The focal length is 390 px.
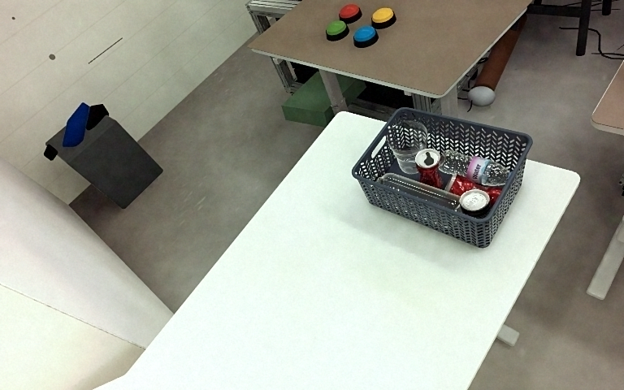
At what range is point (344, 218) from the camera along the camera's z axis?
0.930m

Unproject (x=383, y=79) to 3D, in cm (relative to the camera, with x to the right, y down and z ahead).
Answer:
(21.9, -35.3, 118.9)

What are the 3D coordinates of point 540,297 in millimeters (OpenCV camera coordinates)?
(871, 391, 1483)

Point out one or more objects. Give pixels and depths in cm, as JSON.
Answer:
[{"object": "dark gray plastic basket", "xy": [455, 233], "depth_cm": 78.7}, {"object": "clear plastic cup", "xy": [413, 132], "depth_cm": 91.3}, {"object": "crushed red can", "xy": [429, 174], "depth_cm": 82.8}]

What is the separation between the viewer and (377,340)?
0.739 m

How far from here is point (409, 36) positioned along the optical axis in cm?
127.3

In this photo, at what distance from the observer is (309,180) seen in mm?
1039

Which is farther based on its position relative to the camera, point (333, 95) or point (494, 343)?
point (333, 95)

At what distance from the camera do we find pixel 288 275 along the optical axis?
0.887m

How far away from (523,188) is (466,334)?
342mm

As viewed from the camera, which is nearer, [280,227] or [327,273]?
[327,273]

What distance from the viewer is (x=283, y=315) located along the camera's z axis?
0.832 metres

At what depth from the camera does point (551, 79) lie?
2095mm

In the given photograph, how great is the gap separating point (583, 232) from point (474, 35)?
0.964 metres

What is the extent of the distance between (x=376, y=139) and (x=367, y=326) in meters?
0.399

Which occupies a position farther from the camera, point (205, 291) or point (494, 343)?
point (494, 343)

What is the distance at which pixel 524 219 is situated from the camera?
0.787 m

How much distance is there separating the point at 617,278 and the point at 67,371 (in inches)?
70.53
